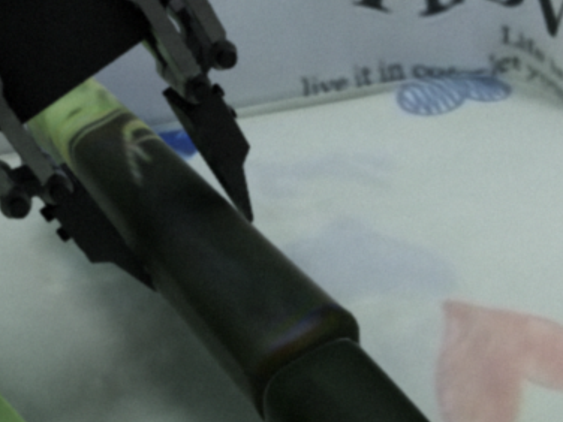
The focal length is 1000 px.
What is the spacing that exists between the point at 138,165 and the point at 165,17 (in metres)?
0.09

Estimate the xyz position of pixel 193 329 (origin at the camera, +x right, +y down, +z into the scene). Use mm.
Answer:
(-29, 39, 326)

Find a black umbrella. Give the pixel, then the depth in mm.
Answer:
[228,294], 309 mm

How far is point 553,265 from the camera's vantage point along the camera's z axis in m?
0.45

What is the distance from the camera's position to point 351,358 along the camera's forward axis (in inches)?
11.31

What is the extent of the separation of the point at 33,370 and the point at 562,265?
0.23 metres

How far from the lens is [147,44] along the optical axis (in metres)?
0.32

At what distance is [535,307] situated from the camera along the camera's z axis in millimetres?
421

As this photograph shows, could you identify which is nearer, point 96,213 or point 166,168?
point 96,213

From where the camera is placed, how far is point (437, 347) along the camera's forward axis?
1.299 ft

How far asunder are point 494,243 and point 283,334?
0.20 metres

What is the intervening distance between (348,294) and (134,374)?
10.1 cm

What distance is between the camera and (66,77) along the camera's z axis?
0.29m

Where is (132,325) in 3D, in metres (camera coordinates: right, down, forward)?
(-0.061, 0.047, 0.405)

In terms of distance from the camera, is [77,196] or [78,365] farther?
[78,365]

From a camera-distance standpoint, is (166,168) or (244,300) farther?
(166,168)

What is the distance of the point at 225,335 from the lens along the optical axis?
0.30 meters

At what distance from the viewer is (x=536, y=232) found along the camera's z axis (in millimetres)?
474
